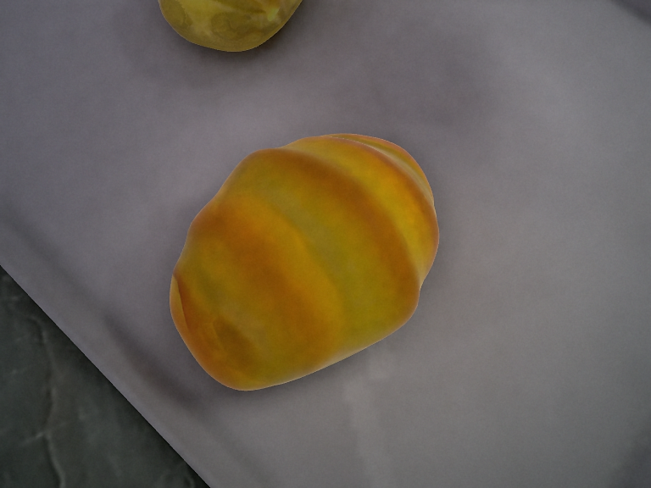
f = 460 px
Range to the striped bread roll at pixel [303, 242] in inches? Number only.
4.5
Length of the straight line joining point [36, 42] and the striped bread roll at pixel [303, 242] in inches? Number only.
6.6
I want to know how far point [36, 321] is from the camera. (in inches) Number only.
6.3
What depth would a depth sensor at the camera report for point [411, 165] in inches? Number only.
5.7
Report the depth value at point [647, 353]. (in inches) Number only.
6.3
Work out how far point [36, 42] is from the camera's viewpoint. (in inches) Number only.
7.7
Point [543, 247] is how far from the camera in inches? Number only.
6.8
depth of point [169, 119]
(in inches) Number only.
7.3
